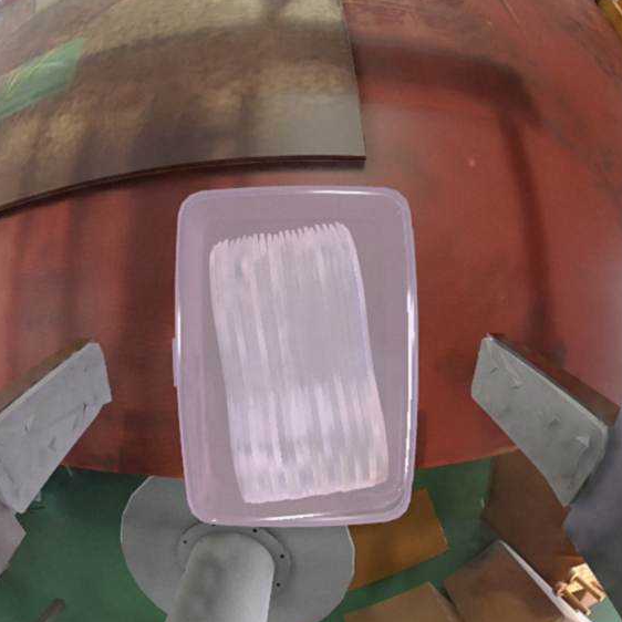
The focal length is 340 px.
distance camera the translucent plastic box seen at (265, 263)
Answer: In this image, the depth of the translucent plastic box seen at (265, 263) is roughly 78 millimetres.
distance camera the flat rectangular board seen at (258, 83)
Answer: In this image, the depth of the flat rectangular board seen at (258, 83) is roughly 105 millimetres.
distance camera the spot at pixel (267, 43)
Answer: In this image, the depth of the spot at pixel (267, 43) is roughly 107 millimetres.
distance camera the spot at pixel (204, 579)
Answer: In this image, the depth of the spot at pixel (204, 579) is roughly 424 millimetres.
distance camera the spot at pixel (254, 91)
Answer: In this image, the depth of the spot at pixel (254, 91) is roughly 105 millimetres.
